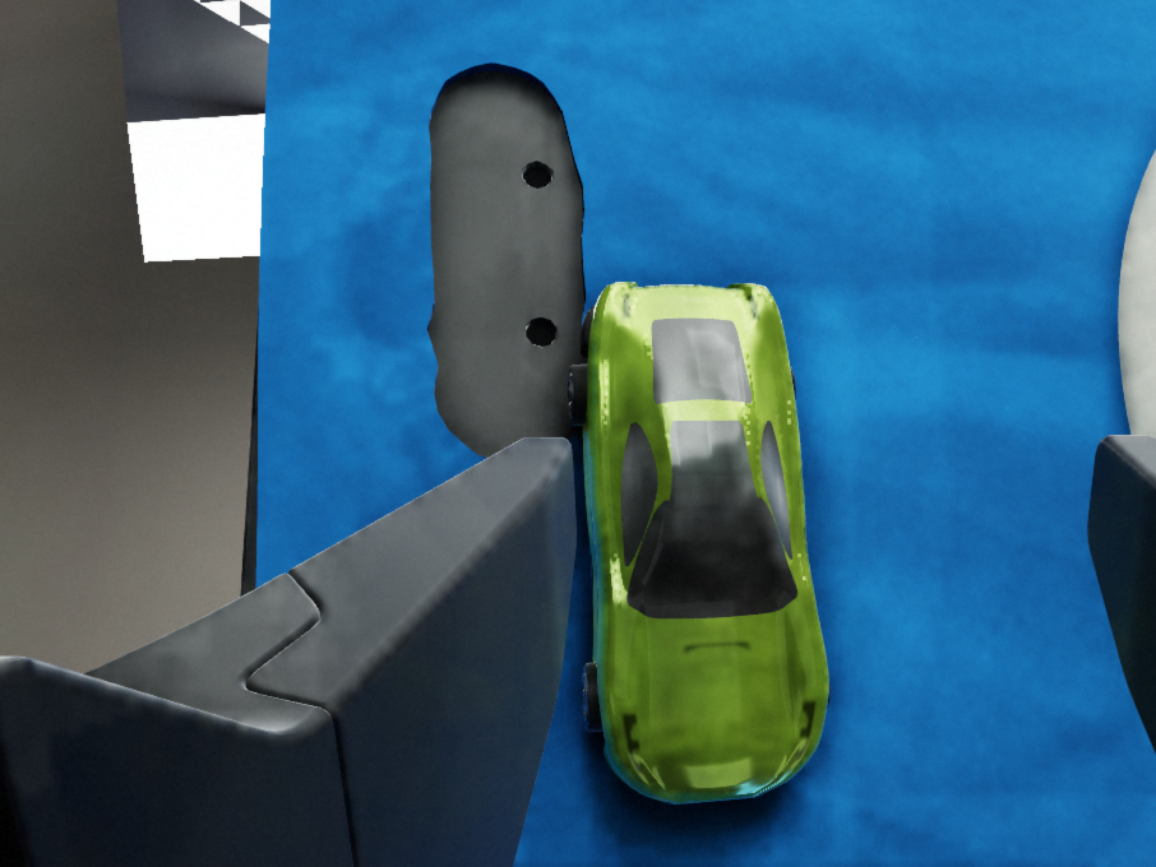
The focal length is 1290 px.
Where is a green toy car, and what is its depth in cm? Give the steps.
Position in the image: (740, 620)
Edges: (686, 285), (711, 800)
Size in the image = √((711 − 686)² + (800 − 285)²) = 516 px
Physical size ≈ 7.4 cm
Depth = focal length × physical size / size in the image = 1290 × 7.4 / 516 = 18.5 cm
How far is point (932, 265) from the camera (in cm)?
22.7
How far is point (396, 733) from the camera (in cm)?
6.7
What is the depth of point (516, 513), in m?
0.088
